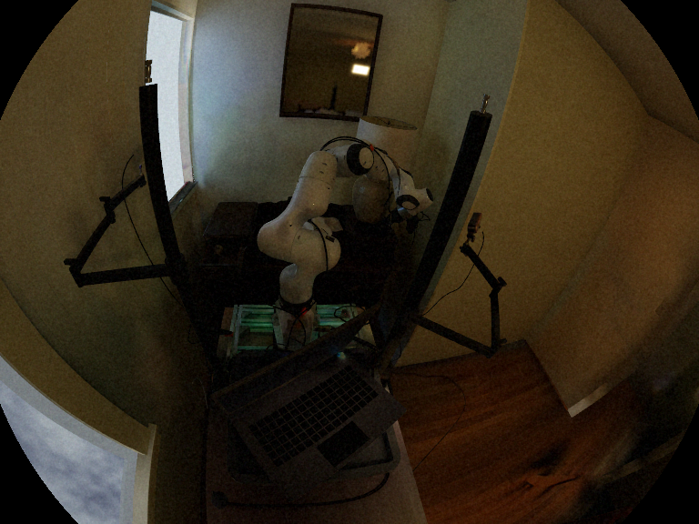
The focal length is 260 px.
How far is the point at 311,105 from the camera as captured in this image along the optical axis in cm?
118.4

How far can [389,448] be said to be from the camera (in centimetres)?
49.7

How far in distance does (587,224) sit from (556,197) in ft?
1.89

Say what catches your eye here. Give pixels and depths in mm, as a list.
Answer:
- laptop (279, 403): 520 mm

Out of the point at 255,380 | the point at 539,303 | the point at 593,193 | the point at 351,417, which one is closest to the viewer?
the point at 255,380

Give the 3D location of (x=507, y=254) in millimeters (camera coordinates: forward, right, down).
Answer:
(1248, 868, -43)

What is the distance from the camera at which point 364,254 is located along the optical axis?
137.6cm

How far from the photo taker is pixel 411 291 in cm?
61.0

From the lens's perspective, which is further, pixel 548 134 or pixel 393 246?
pixel 393 246

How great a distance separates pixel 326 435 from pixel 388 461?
0.541ft

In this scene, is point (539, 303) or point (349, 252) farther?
point (539, 303)

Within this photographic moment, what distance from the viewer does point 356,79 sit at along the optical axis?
3.694 ft

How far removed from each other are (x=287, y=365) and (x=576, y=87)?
59.40 inches

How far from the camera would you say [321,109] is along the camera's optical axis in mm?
1206

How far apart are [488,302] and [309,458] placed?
57.69 inches

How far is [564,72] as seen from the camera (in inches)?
24.27

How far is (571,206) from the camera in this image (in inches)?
43.51

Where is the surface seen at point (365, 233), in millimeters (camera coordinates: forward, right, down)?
(1342, 83, -149)
